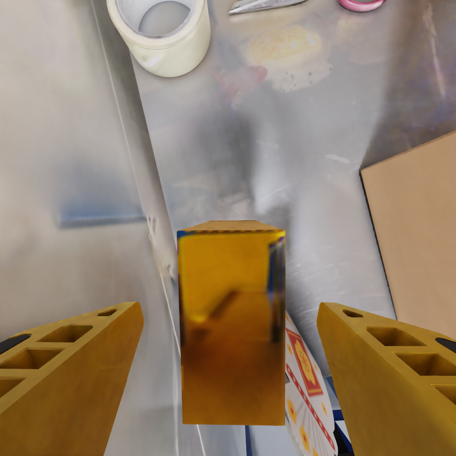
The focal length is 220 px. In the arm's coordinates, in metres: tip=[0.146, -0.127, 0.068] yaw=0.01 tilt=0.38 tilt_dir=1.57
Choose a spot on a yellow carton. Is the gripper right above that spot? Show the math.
Yellow carton: at (236, 277)
Spot straight below the gripper: (228, 292)
Error right in the image ≈ 0.005 m
Error up in the image ≈ 0.008 m
Image right, in the arm's axes = (cos(yaw), sin(yaw)) = (cos(0.01), sin(0.01)) = (1.000, 0.010)
Image up, in the arm's axes = (-sin(yaw), cos(yaw)) = (-0.010, 1.000)
Move = error right × image right + error up × image up = 0.005 × (1.000, 0.010) + 0.008 × (-0.010, 1.000) = (0.005, 0.008) m
Target = tip + move = (0.146, -0.127) + (0.005, 0.008) = (0.151, -0.119) m
Length of the move = √(0.005² + 0.008²) = 0.009 m
Lined up (within 0.02 m)? 0.009 < 0.02, so yes
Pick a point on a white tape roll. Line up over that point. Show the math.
White tape roll: at (191, 46)
Spot straight below the gripper: (228, 292)
Error right in the image ≈ -0.038 m
Error up in the image ≈ 0.216 m
Image right, in the arm's axes = (cos(yaw), sin(yaw)) = (cos(0.01), sin(0.01)) = (1.000, 0.010)
Image up, in the arm's axes = (-sin(yaw), cos(yaw)) = (-0.010, 1.000)
Move = error right × image right + error up × image up = -0.038 × (1.000, 0.010) + 0.216 × (-0.010, 1.000) = (-0.040, 0.216) m
Target = tip + move = (0.146, -0.127) + (-0.040, 0.216) = (0.106, 0.089) m
Length of the move = √((-0.040)² + 0.216²) = 0.220 m
Lined up before the move (within 0.02 m)? 0.220 ≥ 0.02, so no
